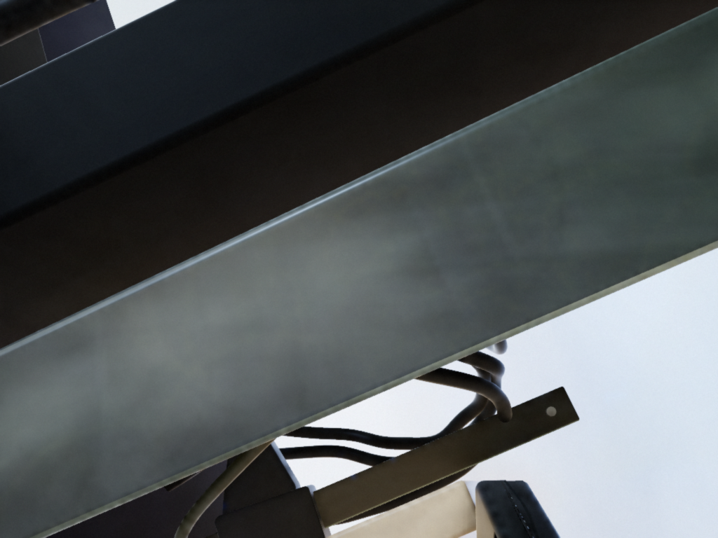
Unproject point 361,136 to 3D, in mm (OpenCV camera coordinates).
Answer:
(1, -41, 204)

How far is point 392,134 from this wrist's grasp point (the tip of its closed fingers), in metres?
0.12

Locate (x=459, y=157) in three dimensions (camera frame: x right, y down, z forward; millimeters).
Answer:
(8, -9, 53)

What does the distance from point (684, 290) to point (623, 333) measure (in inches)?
4.21

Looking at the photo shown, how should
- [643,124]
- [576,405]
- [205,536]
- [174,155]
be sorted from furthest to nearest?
1. [576,405]
2. [205,536]
3. [174,155]
4. [643,124]

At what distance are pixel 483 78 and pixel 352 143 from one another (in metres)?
0.04

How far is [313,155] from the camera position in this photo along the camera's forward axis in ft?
0.67

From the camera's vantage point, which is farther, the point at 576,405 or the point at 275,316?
the point at 576,405

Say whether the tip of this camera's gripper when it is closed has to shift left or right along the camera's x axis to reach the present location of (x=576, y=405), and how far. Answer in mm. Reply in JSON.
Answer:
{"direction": "right", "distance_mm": 268}

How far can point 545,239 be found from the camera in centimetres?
5.2

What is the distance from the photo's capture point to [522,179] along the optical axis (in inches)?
2.06

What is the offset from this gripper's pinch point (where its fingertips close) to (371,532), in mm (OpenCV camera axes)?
(-31, 11, 19)

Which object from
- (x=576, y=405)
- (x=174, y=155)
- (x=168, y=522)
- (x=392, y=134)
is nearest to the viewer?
(x=174, y=155)

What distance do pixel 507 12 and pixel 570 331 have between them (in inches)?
32.74

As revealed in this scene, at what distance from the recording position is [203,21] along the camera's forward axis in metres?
0.18

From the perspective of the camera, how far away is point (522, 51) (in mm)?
197

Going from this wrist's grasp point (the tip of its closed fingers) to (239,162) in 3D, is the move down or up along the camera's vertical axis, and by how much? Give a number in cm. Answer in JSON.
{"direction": "up", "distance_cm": 9.1}

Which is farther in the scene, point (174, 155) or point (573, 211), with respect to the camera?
point (174, 155)

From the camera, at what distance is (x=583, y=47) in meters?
0.21

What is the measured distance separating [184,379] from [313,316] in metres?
0.01

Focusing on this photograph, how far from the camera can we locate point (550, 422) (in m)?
0.30

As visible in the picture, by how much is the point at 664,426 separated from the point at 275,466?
0.75m

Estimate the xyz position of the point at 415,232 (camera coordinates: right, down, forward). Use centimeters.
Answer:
(0.5, -0.3, 5.3)

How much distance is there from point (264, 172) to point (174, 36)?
4.5 centimetres

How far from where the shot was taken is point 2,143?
0.18 metres

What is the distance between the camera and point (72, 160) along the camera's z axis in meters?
0.18

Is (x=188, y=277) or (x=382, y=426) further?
(x=382, y=426)
